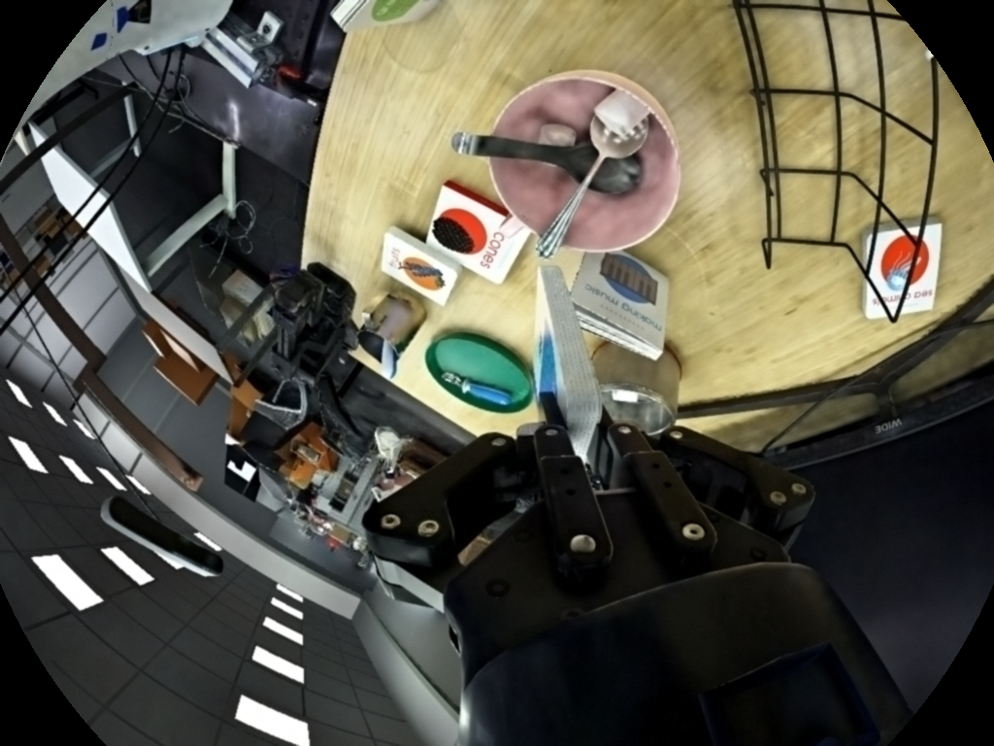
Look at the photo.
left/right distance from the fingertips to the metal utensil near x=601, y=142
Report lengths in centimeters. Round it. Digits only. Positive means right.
4
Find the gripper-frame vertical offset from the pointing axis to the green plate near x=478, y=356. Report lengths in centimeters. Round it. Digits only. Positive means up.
-9
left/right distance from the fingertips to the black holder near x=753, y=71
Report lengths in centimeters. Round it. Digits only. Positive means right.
12
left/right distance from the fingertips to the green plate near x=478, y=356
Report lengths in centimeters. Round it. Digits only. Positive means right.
-7
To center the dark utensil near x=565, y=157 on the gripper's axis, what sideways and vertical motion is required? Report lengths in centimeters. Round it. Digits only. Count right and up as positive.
[2, 15]
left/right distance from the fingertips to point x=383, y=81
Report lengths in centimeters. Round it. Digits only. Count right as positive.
-14
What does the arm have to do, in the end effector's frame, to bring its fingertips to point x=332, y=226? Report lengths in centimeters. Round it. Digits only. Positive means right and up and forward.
[-27, 11, 33]
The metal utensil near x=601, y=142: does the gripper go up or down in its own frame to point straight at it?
up
